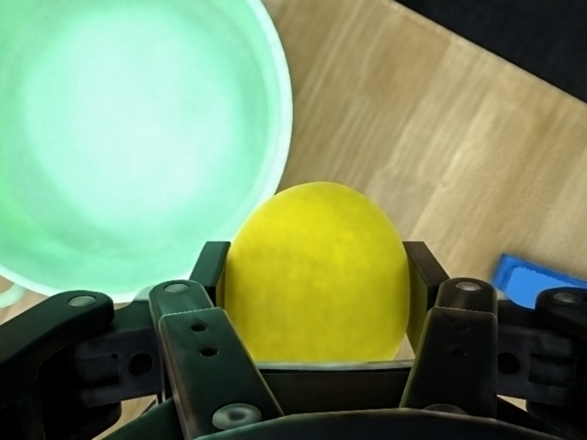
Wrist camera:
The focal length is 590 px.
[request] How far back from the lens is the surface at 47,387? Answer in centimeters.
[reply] 11.6 cm.
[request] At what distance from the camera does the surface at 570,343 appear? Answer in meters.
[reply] 0.116 m.
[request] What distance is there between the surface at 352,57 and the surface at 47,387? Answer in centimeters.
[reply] 21.4 cm.
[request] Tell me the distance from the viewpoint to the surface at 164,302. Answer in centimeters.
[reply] 11.8 cm.
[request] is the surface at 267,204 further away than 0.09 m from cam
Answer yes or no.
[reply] Yes.
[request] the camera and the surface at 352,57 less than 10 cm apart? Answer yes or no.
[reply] No.
